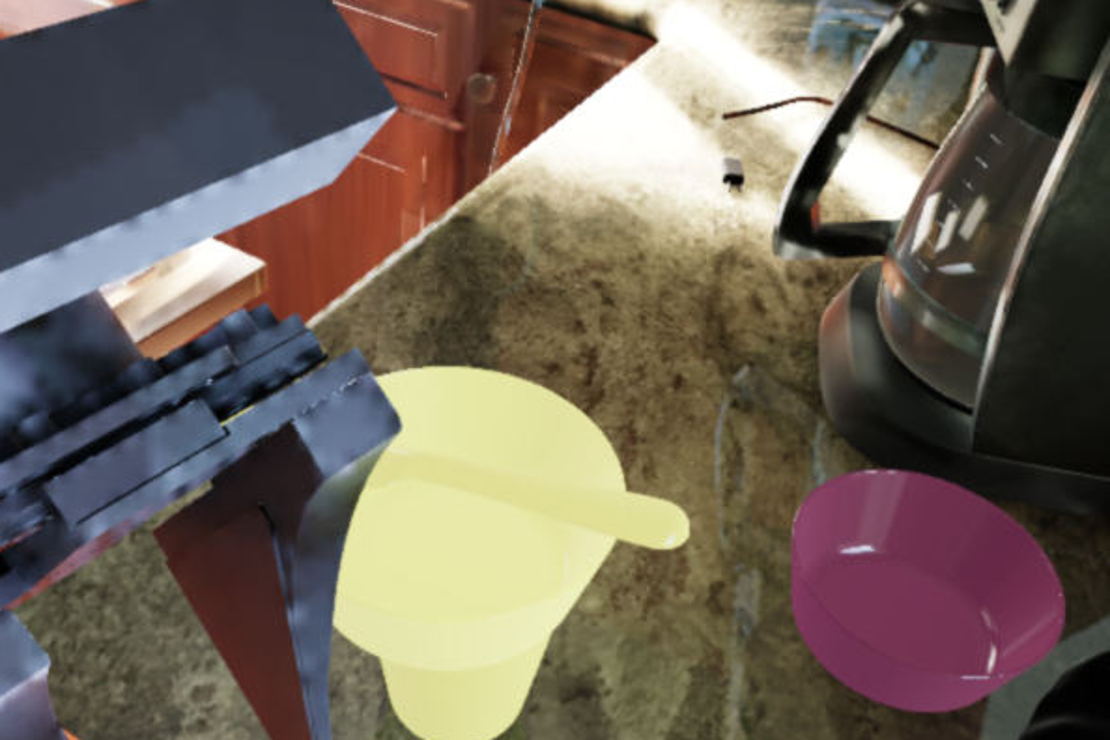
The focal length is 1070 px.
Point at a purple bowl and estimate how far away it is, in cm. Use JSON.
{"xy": [946, 604], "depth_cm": 51.7}
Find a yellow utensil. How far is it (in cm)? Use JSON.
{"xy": [666, 531], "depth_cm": 34.8}
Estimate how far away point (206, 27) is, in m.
0.140
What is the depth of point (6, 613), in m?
0.153
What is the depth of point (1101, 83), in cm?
42.7
